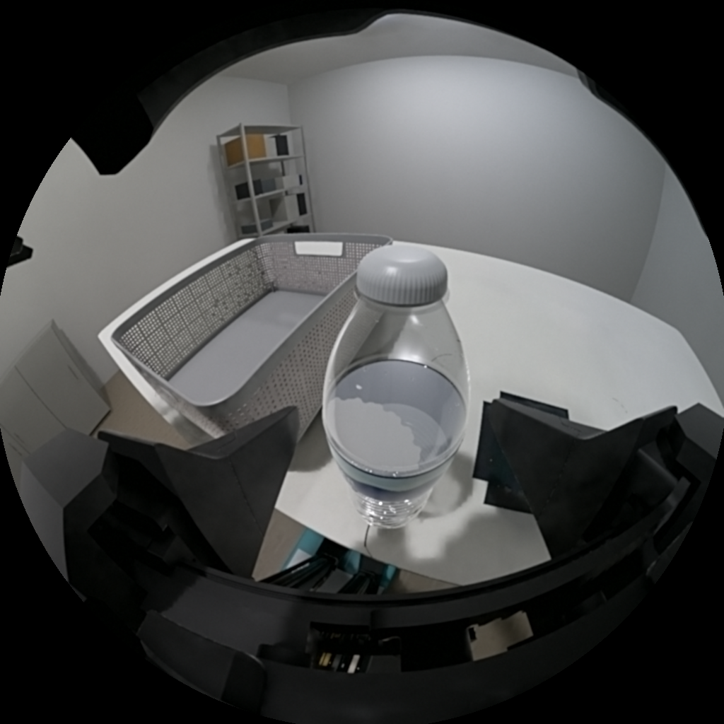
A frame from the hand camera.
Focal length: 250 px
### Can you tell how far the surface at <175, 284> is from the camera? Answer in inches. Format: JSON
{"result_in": 12.2}

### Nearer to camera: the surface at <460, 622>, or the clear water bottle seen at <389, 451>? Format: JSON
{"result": "surface at <460, 622>"}

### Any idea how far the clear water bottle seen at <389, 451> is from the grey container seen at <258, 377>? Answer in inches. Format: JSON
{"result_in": 4.3}

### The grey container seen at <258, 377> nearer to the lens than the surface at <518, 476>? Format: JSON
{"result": false}

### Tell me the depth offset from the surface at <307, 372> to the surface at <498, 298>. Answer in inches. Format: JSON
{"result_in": 9.0}

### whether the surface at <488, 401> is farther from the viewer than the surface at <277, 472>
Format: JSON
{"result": true}

